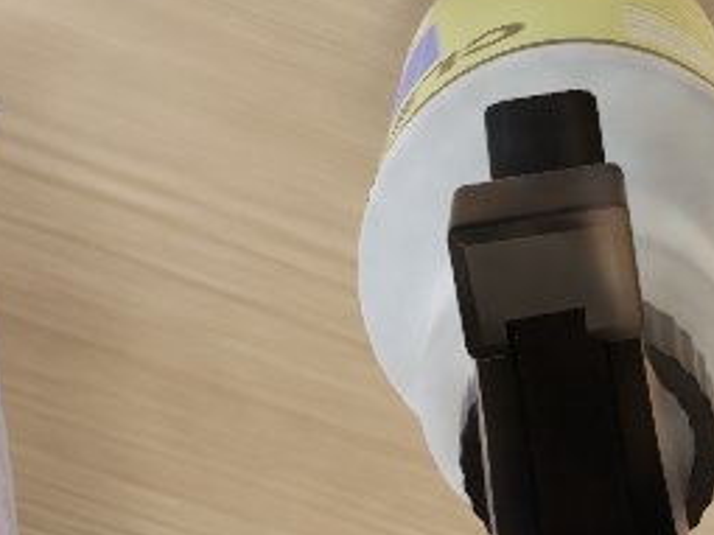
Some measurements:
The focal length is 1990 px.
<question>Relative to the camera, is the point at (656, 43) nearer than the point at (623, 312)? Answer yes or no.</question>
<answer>no</answer>
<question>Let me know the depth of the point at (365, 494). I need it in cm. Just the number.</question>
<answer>46</answer>
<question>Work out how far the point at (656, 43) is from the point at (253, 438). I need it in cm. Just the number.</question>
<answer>17</answer>
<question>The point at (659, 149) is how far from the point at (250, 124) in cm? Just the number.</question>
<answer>16</answer>
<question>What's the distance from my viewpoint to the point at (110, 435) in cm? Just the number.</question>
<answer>46</answer>
